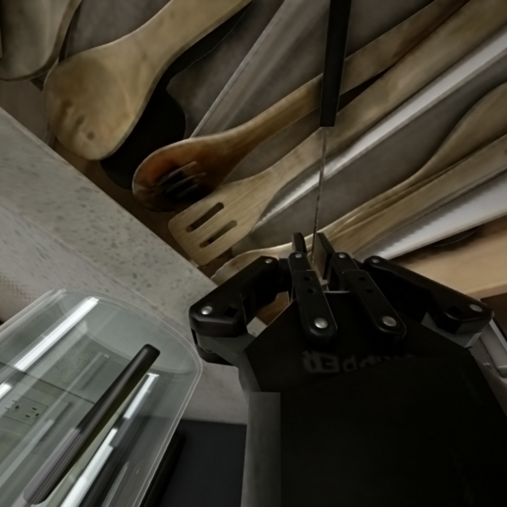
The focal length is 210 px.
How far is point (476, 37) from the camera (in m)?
0.121
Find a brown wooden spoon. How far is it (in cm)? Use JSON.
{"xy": [248, 137], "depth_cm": 16.3}
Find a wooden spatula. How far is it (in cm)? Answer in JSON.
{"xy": [475, 134], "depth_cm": 15.2}
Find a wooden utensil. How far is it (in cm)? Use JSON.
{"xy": [349, 124], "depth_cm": 15.7}
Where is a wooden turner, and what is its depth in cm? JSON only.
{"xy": [350, 240], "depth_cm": 19.5}
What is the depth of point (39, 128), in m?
0.246
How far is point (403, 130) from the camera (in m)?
0.169
